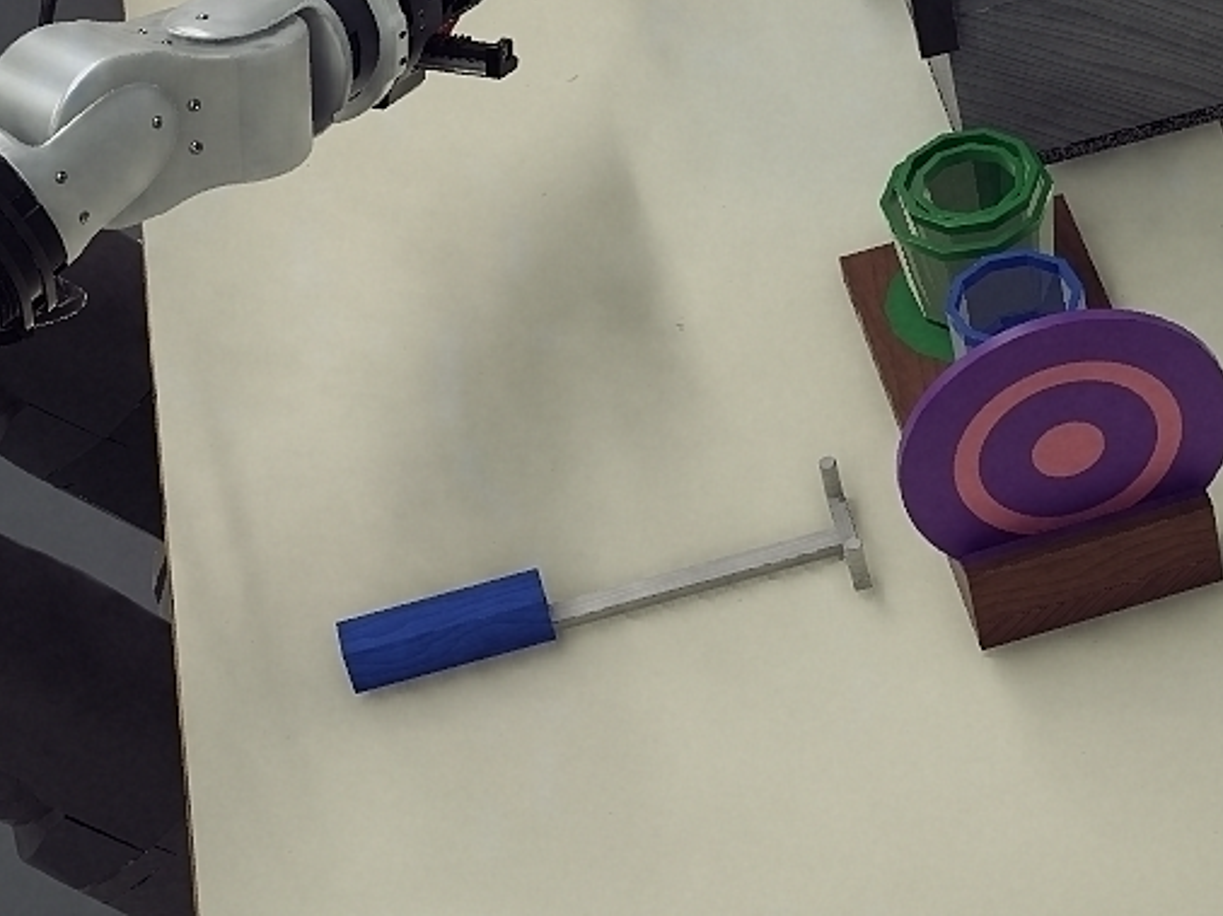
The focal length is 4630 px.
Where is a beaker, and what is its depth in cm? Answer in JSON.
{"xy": [946, 235], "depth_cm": 158.9}
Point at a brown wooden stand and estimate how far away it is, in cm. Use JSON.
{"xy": [1055, 569], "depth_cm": 150.9}
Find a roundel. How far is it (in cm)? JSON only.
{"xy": [965, 472], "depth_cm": 148.9}
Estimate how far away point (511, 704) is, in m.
1.543
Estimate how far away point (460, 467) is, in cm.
162.9
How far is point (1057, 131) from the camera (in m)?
1.684
